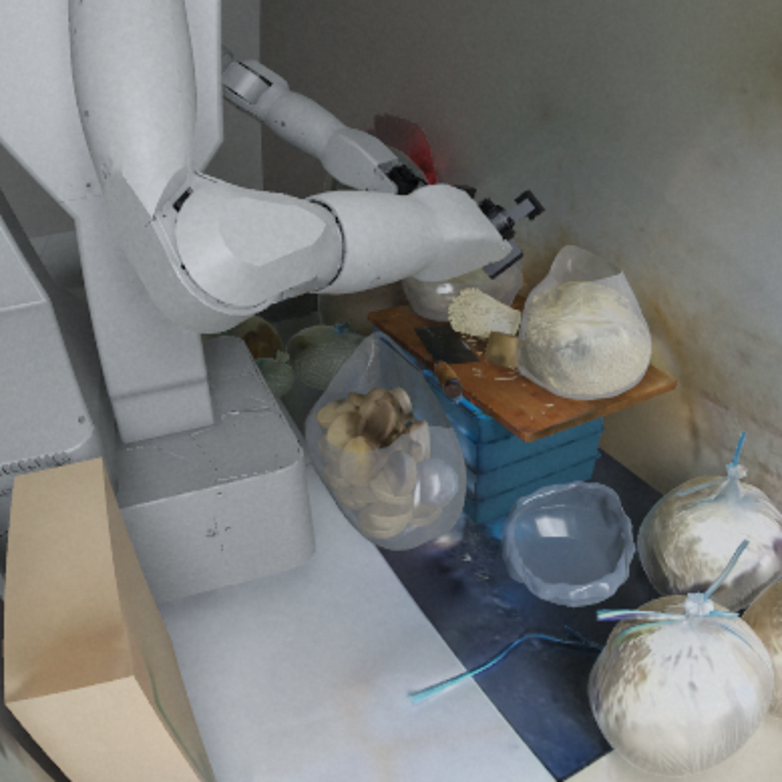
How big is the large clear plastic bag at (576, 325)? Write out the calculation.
Actual size: about 23.1 cm
Endpoints: (526, 300), (648, 361)
Size in the image = sqrt((648 - 526)^2 + (361 - 300)^2) = 136 px
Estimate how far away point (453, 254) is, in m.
0.71
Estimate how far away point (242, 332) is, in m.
1.48
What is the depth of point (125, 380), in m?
0.79
